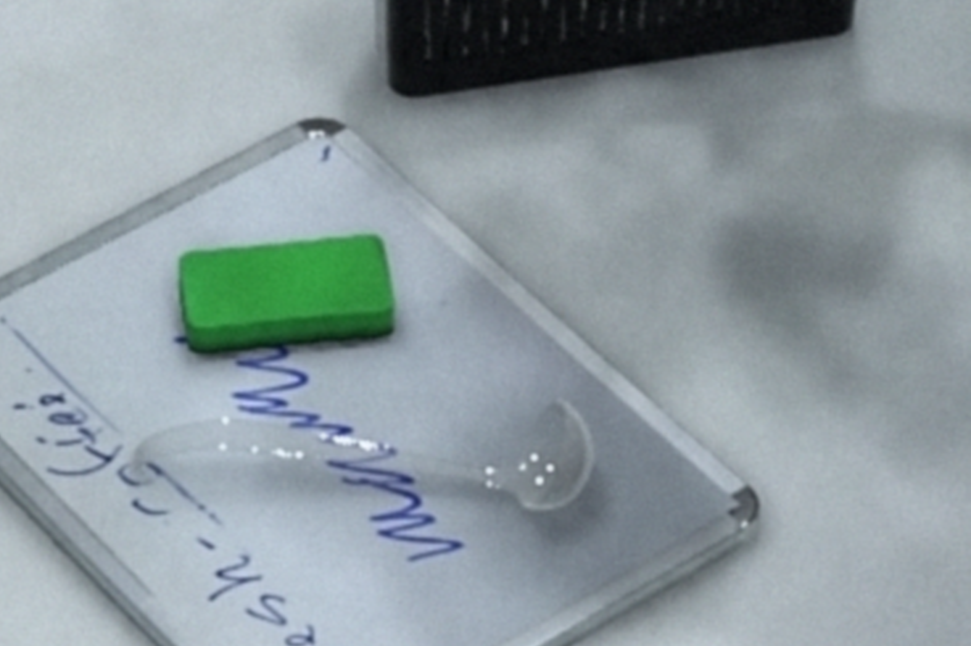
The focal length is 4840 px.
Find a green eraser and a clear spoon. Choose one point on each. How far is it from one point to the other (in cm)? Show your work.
Green eraser: pixel (217, 309), depth ≈ 241.2 cm
Clear spoon: pixel (539, 481), depth ≈ 234.8 cm
Offset in the image plane ≈ 17.7 cm
Depth offset = 241.2 - 234.8 = 6.4 cm
Straight-line distance = √(offset in the image plane² + depth offset²) = √(17.7² + 6.4²) = 18.8 cm
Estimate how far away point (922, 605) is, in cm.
230.8
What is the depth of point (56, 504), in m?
2.356
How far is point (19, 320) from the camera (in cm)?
244.4
